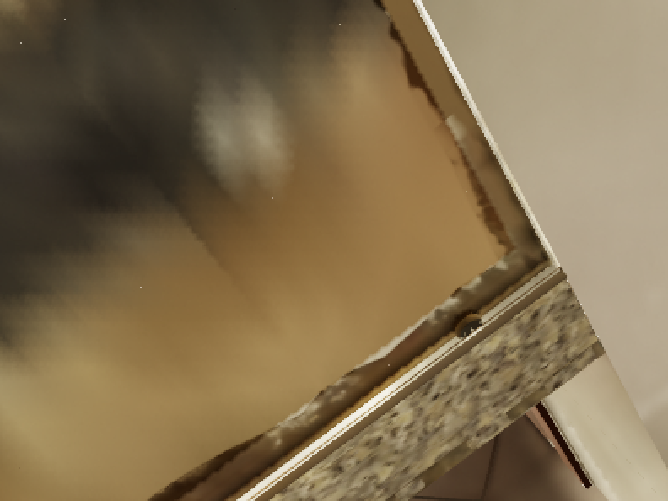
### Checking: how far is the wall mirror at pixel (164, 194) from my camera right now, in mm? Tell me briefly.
The wall mirror at pixel (164, 194) appears at a camera distance of 898 millimetres.

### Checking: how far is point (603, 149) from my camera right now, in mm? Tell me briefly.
Point (603, 149) appears at a camera distance of 2432 millimetres.

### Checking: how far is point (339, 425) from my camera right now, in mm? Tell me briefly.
Point (339, 425) appears at a camera distance of 1090 millimetres.

